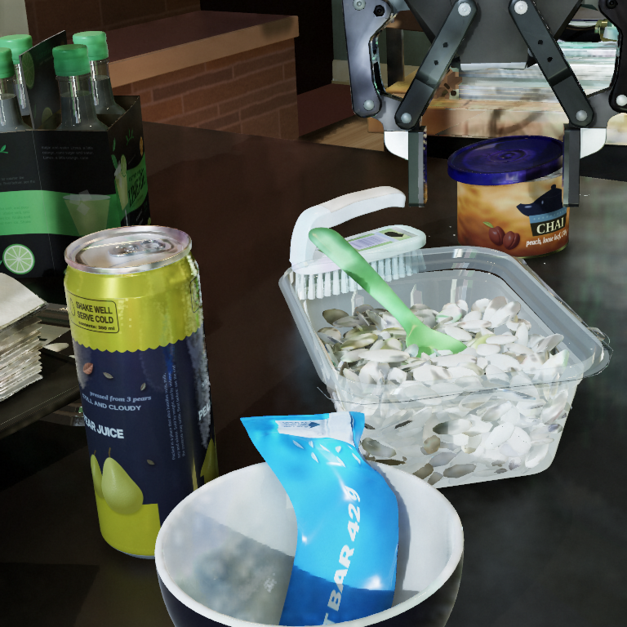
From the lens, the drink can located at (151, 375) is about 49.3 cm away.
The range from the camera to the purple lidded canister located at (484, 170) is 85.2 cm.
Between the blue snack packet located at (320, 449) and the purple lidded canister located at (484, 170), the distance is 42.5 cm.
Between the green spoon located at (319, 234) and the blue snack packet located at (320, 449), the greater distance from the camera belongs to the green spoon.
